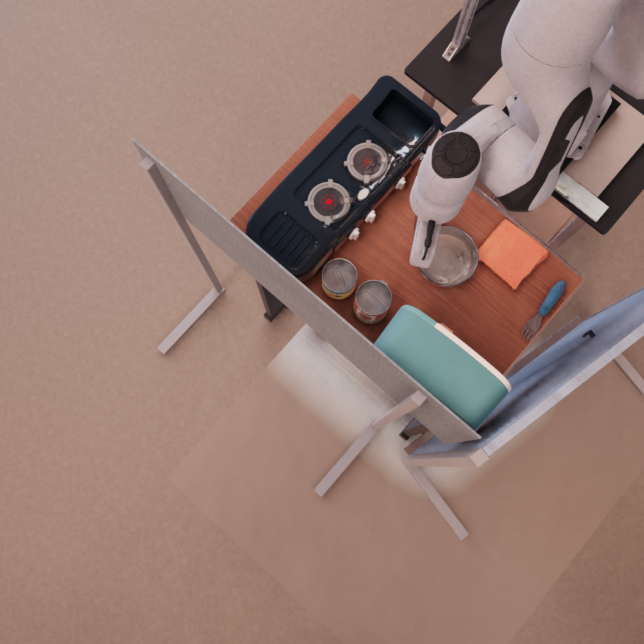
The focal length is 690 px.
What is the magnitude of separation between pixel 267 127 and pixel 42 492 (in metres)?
1.275

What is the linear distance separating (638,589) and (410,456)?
2.423 ft

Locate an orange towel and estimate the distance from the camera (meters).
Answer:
(509, 249), 1.345 meters

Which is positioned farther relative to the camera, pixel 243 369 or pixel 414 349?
pixel 243 369

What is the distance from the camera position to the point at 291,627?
1.885 m

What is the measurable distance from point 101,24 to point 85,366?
3.674 feet

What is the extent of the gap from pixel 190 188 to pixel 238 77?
119.1 centimetres

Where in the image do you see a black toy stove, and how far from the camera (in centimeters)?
[322,179], 133.6 centimeters

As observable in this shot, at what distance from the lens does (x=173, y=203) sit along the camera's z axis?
136.7 centimetres

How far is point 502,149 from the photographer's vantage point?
1.035 m

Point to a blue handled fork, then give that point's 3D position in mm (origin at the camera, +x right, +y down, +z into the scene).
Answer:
(554, 295), at (442, -50, 1316)

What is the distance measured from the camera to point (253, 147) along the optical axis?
2166mm

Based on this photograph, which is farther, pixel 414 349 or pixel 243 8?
pixel 243 8

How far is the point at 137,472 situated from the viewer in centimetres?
196.5

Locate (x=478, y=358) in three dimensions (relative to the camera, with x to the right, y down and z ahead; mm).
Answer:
(262, 61, 1156)

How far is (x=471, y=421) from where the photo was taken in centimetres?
113.9

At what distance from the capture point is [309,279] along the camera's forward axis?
134.0 centimetres

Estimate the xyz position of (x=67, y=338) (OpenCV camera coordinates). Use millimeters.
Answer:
(-750, 49, 2041)

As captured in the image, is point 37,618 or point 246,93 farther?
point 246,93

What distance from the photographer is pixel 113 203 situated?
6.975ft
